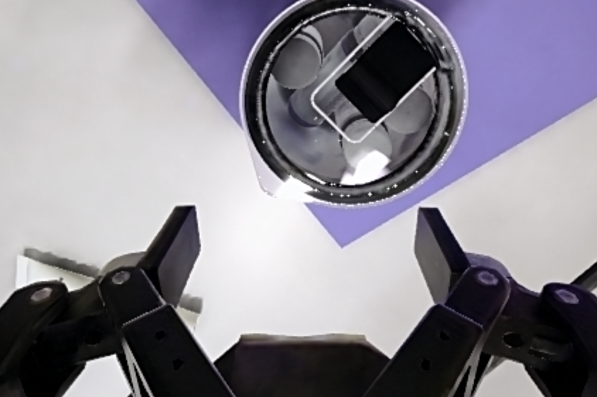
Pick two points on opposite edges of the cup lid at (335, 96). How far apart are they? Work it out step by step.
Real size ~ 8.5 cm
Edges: (239, 96), (467, 96)
Apparent size = 467 - 239 = 228 px
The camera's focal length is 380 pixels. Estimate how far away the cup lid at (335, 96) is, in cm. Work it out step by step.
Depth = focal length * real size / apparent size = 380 * 8.5 / 228 = 14.2 cm
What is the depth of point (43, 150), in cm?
26.6
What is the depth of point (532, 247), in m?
0.289
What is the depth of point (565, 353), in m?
0.102
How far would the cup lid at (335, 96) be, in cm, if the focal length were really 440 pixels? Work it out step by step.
Depth = focal length * real size / apparent size = 440 * 8.5 / 228 = 16.4 cm
